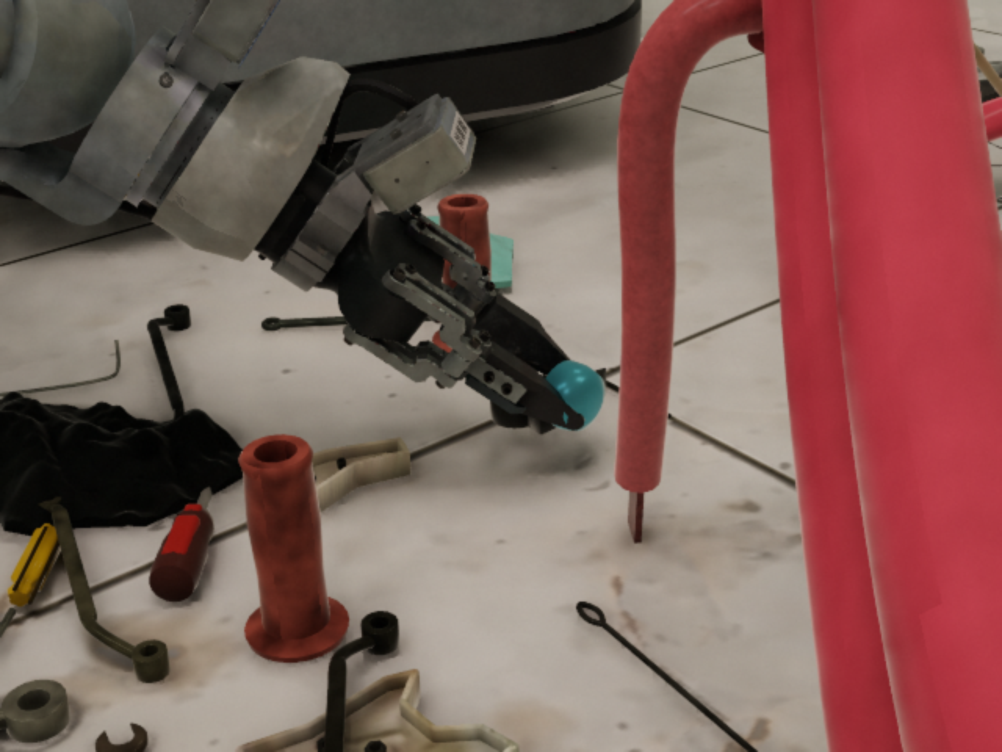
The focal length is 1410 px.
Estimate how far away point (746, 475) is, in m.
0.68
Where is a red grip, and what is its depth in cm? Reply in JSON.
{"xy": [265, 462], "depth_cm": 53.8}
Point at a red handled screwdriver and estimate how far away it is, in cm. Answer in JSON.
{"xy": [188, 556], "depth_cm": 60.4}
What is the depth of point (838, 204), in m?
0.30
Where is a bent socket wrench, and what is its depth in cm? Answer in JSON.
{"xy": [147, 660], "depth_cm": 55.4}
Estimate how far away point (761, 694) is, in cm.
54.2
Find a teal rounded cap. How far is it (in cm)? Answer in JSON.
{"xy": [580, 376], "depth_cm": 65.8}
